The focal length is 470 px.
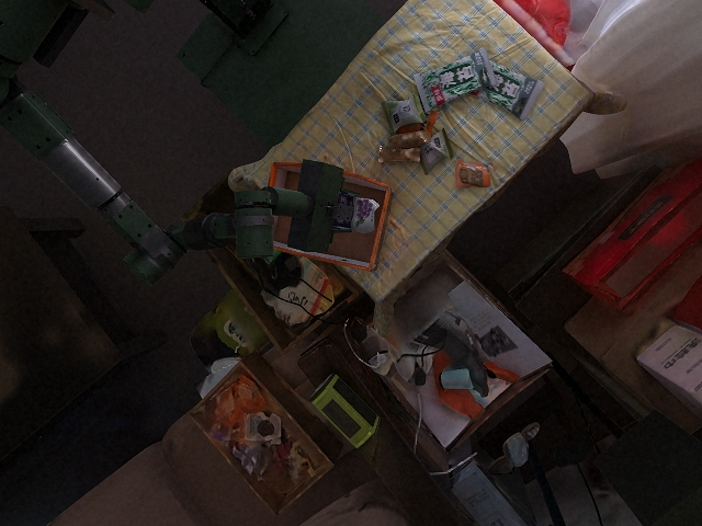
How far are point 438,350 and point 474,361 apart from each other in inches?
3.60

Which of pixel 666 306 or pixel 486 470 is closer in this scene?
pixel 666 306

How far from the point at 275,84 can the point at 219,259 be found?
1.985 ft

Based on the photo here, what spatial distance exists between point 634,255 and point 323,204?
23.25 inches

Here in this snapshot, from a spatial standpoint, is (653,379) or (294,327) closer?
(653,379)

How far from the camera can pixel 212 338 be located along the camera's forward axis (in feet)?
4.62

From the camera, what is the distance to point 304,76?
1434mm

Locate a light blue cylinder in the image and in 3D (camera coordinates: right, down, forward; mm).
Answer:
[457, 380], at (262, 289, 1149)

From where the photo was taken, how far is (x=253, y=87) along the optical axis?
4.812 ft

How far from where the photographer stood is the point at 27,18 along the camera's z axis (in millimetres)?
635

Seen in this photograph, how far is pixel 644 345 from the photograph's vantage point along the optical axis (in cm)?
86.2

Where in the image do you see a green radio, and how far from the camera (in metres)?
[359,416], 1.006 metres

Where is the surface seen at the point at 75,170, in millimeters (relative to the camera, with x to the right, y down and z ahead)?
(-466, -156, 791)

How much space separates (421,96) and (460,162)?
15.7 centimetres

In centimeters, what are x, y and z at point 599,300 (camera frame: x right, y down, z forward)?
(55.7, 8.5, 105.1)

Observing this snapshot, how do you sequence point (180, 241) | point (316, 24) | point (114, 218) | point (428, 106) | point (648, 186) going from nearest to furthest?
point (114, 218) → point (180, 241) → point (428, 106) → point (648, 186) → point (316, 24)

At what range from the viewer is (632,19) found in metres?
0.72

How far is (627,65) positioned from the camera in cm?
82.0

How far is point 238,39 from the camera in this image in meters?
1.45
